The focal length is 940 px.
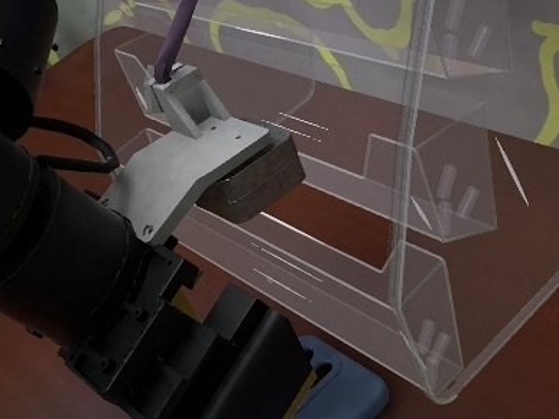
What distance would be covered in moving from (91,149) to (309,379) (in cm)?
48.0

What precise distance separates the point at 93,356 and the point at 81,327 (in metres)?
0.012

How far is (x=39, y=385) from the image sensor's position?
59.6cm

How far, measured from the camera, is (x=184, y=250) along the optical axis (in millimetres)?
646

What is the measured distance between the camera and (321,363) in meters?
0.495

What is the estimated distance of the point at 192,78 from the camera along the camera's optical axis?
414 mm

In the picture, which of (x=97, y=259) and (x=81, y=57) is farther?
(x=81, y=57)

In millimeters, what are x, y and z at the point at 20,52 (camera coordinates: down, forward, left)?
(-61, 369, 100)

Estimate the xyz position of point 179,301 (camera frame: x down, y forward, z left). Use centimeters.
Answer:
(4.6, 47.8, 5.0)

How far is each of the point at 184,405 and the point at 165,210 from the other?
0.077m

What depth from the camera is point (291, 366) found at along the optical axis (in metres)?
0.382

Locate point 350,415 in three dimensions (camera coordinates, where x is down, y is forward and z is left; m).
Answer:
(0.100, 0.459, -0.035)

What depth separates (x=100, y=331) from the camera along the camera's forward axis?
1.234 ft

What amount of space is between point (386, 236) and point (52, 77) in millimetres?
538

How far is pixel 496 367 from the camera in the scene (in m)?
0.458

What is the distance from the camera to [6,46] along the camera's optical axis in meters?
0.363

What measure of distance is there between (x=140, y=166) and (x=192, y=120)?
0.030 metres

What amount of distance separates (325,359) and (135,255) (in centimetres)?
15.3

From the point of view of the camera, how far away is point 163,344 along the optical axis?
0.364 m

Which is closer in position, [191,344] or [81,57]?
[191,344]
